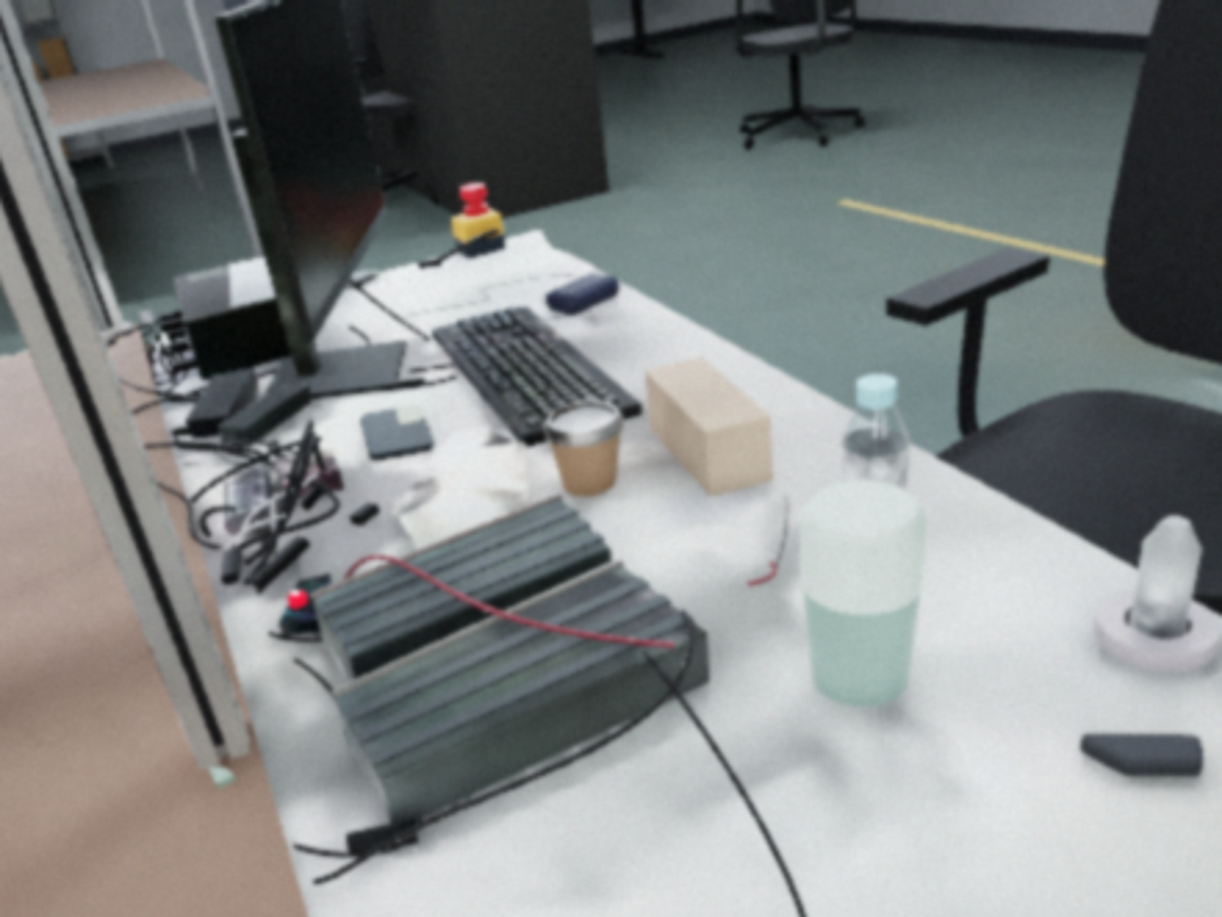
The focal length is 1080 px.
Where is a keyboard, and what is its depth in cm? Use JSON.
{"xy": [486, 355], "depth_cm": 141.7}
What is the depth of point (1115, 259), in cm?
155.9
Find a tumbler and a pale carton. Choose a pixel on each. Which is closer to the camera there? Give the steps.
Tumbler: at (871, 569), depth ≈ 70.4 cm
Pale carton: at (724, 414), depth ≈ 104.5 cm
Comparison: 70.4 < 104.5
Answer: tumbler
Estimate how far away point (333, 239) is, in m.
1.312
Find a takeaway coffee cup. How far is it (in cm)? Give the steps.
Location: (597, 422)
Edges: (583, 402), (583, 495)
Apparent span = 495 - 402 = 93 px
Physical span ≈ 10.0 cm
Distance from the camera = focal length × physical span / apparent span = 1080 × 10.0 / 93 = 116.1 cm
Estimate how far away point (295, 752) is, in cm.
81.4
